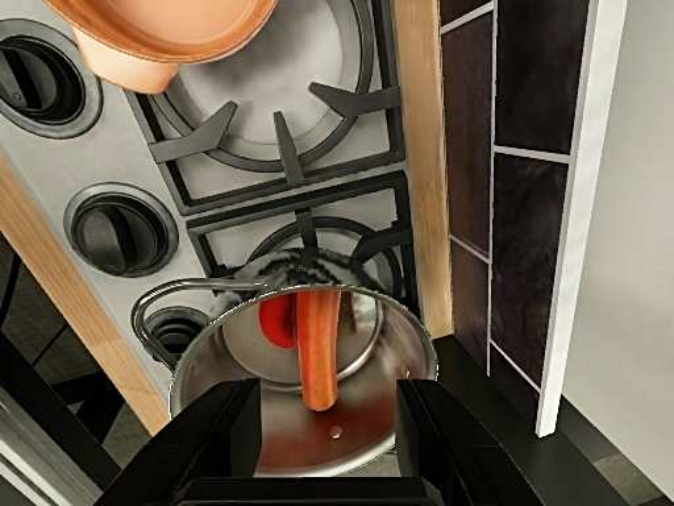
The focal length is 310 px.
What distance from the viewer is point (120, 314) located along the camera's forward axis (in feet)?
0.657

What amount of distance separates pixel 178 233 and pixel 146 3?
110 mm

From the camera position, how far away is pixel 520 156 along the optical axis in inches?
5.67

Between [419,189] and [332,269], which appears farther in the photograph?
[419,189]

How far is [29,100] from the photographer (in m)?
0.132

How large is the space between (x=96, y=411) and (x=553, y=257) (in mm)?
1030

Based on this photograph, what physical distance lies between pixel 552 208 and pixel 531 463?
0.149 meters

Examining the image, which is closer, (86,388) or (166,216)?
(166,216)

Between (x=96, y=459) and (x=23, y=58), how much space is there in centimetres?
36.2

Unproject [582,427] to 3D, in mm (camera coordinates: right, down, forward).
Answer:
(595, 423, 744)

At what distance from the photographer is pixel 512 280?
0.174 metres

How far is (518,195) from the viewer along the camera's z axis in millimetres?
153

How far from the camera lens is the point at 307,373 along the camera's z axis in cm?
19.1

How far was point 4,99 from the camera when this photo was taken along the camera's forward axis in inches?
5.36

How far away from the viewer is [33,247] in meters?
0.187

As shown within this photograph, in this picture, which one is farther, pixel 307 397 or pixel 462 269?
pixel 462 269

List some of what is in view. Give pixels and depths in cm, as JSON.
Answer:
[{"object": "knob", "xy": [107, 222], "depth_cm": 15.6}, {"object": "orange red sausage", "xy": [324, 306], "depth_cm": 16.8}]

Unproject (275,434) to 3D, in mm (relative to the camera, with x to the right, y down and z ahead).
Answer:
(-38, 112, 190)
